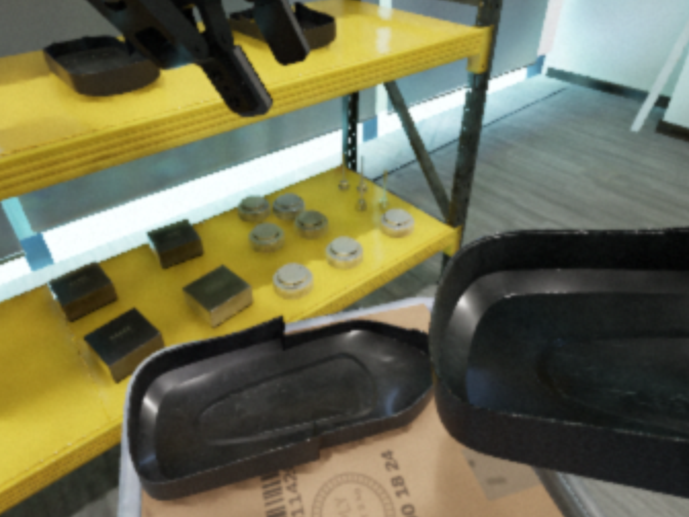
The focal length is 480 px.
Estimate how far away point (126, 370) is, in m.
0.937
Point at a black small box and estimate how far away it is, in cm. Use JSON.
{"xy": [76, 294], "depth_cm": 107.2}
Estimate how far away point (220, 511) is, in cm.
40.5
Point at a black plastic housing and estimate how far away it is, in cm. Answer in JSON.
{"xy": [173, 409], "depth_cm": 47.9}
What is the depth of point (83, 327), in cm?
106.5
